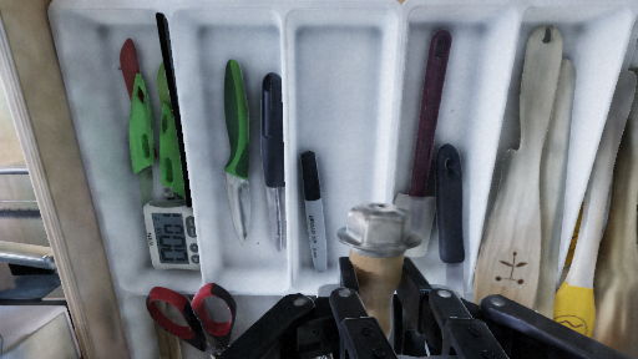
Q1. In the wrist view, how should the gripper be shifted to sit in line with the black handled utensil @ (451, 192), in millimeters?
A1. right: 106 and up: 23

Q2. How far am I from the wooden spoon @ (555, 193), measured at the fingertips, in millimeters? Digits only.
A2. 242

Q3. What is the two-direction offset between the gripper axis and the wooden spatula @ (518, 196), in millimeters?
A3. right: 168 and up: 21

Q4. is the maroon handled spatula @ (435, 82) on the gripper's right side
Write 1 for yes and 0 for no.
A4. 1

Q5. What's the forward offset of the wooden spatula @ (518, 196) from the fingertips along the tool axis, in millimeters? Digits only.
A5. 122

